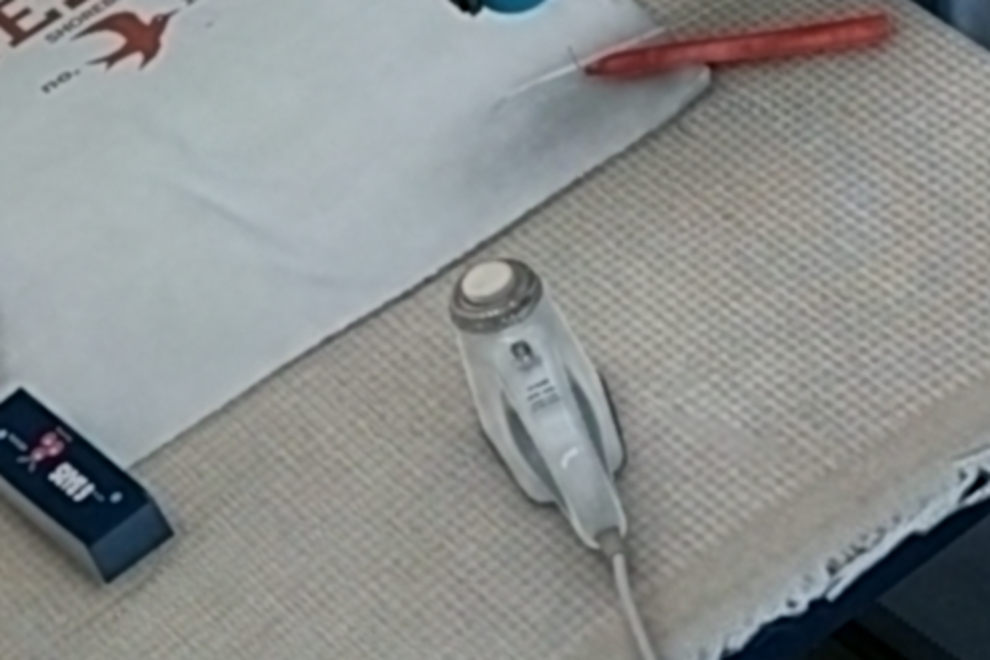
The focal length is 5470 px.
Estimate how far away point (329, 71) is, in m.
3.55
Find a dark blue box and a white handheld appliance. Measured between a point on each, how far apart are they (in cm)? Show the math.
Dark blue box: at (95, 488), depth ~ 325.3 cm
White handheld appliance: at (544, 450), depth ~ 305.2 cm
Offset across the image ~ 25.2 cm
Depth offset = 325.3 - 305.2 = 20.1 cm
Straight-line distance = sqrt(offset across the image**2 + depth offset**2) = sqrt(25.2**2 + 20.1**2) = 32.2 cm
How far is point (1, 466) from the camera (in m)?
3.31
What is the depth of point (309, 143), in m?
3.49
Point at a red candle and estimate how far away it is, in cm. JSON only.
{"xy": [654, 57], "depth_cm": 340.8}
